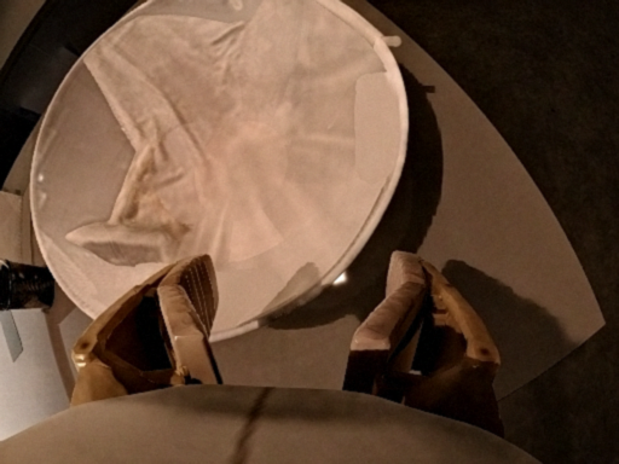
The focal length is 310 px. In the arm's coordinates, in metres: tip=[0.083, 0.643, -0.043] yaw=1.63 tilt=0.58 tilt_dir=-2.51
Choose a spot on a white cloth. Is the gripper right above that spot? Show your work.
White cloth: at (197, 178)
Going straight down, the gripper lands at: (320, 273)
Gap right in the image: about -0.144 m
Gap up in the image: about 0.094 m
Image right, in the arm's axes = (cos(yaw), sin(yaw)) = (cos(1.63), sin(1.63)) = (-0.059, 0.998)
Image up, in the arm's axes = (-sin(yaw), cos(yaw)) = (-0.998, -0.059)
Move = gap right * image right + gap up * image up = -0.144 * (-0.059, 0.998) + 0.094 * (-0.998, -0.059) = (-0.085, -0.149) m
Target = tip + move = (0.083, 0.643) + (-0.085, -0.149) = (-0.002, 0.494) m
Length of the move = sqrt((-0.085)^2 + (-0.149)^2) = 0.172 m
Lined up (within 0.02 m)? 0.172 >= 0.02, so no
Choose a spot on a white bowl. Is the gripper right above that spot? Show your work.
White bowl: at (92, 167)
Going straight down, the gripper lands at: (320, 273)
Gap right in the image: about -0.226 m
Gap up in the image: about 0.098 m
Image right, in the arm's axes = (cos(yaw), sin(yaw)) = (cos(1.63), sin(1.63)) = (-0.059, 0.998)
Image up, in the arm's axes = (-sin(yaw), cos(yaw)) = (-0.998, -0.059)
Move = gap right * image right + gap up * image up = -0.226 * (-0.059, 0.998) + 0.098 * (-0.998, -0.059) = (-0.084, -0.231) m
Target = tip + move = (0.083, 0.643) + (-0.084, -0.231) = (-0.001, 0.412) m
Length of the move = sqrt((-0.084)^2 + (-0.231)^2) = 0.246 m
Lined up (within 0.02 m)? 0.246 >= 0.02, so no
